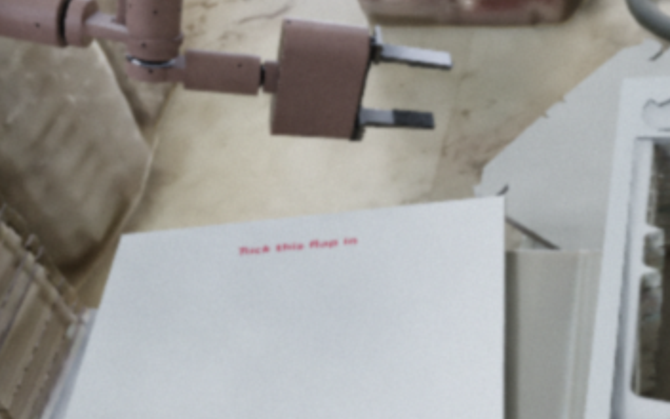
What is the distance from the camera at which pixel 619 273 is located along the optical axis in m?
0.752

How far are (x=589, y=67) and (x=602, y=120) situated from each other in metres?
0.809

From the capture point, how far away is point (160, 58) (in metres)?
1.212

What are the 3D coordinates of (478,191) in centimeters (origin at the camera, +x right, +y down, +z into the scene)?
(18.9, -2.4, 144.5)

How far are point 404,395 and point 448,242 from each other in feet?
0.546

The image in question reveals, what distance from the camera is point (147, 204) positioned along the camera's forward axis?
7.572 feet

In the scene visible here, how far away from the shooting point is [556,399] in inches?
34.55

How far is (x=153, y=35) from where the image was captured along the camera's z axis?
3.929ft

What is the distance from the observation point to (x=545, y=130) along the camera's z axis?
4.896 ft

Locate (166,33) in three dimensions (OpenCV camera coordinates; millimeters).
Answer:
(-182, -190, 1202)

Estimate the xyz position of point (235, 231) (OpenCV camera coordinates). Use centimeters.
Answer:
(-9.8, 2.2, 108.5)

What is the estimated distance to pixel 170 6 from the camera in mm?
1190

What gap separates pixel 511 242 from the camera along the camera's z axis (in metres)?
1.981

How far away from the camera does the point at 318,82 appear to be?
124.4cm

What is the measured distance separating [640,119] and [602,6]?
1.606m

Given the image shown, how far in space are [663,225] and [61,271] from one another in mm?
1462
